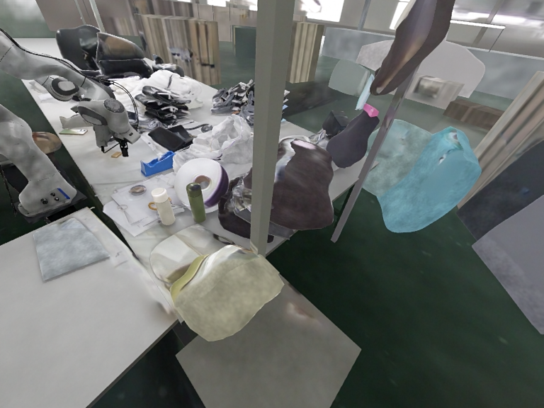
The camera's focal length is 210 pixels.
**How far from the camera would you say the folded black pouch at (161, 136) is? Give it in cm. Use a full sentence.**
From the lens, the folded black pouch at (161, 136) is about 155.7 cm away.

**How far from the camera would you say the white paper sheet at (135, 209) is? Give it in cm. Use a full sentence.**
From the lens, the white paper sheet at (135, 209) is about 108.8 cm away.

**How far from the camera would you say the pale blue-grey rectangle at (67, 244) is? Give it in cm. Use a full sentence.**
From the lens, the pale blue-grey rectangle at (67, 244) is about 90.1 cm away.

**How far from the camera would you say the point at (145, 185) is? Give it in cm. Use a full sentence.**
From the lens, the point at (145, 185) is about 122.7 cm away.

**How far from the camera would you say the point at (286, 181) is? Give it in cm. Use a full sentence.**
From the lens, the point at (286, 181) is about 81.9 cm away.

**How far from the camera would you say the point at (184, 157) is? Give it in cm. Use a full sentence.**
From the lens, the point at (184, 157) is about 135.0 cm away.

